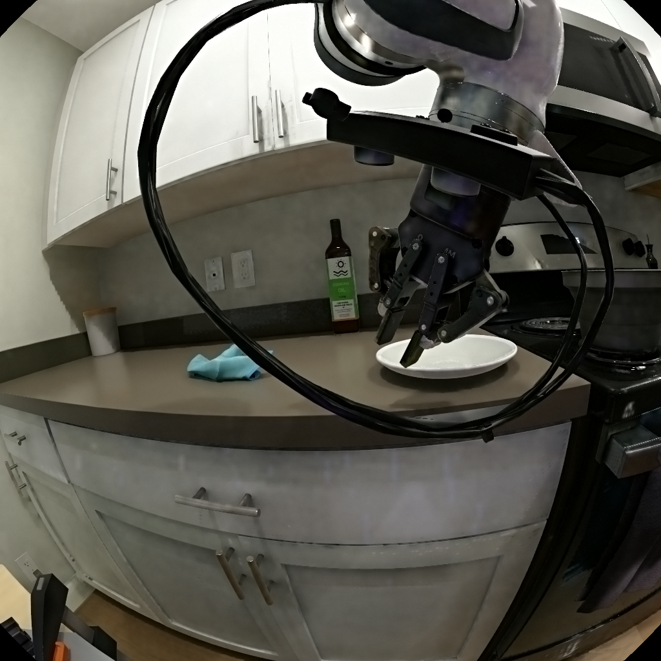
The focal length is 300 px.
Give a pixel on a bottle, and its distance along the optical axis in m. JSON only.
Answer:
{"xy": [335, 261], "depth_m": 0.812}

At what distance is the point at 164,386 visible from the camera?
1.515ft

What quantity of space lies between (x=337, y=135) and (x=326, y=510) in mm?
386

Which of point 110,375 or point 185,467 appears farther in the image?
point 110,375

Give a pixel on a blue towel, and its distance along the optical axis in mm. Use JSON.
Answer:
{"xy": [242, 365], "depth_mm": 464}

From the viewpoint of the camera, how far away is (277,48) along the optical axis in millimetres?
522

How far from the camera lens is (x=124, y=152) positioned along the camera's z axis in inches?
24.80

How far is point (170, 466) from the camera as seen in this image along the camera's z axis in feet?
1.202

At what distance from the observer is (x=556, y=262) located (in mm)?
671

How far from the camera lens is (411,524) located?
1.051ft

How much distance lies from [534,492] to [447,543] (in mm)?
134

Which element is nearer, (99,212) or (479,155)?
(479,155)

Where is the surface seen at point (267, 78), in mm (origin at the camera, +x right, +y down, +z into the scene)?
(-150, -599, 539)

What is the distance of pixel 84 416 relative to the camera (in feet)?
1.238

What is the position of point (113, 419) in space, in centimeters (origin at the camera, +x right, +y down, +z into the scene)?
(-32.4, 13.4, 36.2)

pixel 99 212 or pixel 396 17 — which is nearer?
pixel 396 17

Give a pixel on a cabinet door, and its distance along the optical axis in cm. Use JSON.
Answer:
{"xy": [387, 589], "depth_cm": 35.8}

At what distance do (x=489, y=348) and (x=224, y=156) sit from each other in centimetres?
66.1

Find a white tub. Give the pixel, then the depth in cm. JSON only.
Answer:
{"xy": [101, 337], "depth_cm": 94.8}

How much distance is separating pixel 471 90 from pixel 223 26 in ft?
0.501

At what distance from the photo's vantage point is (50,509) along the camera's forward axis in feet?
1.760
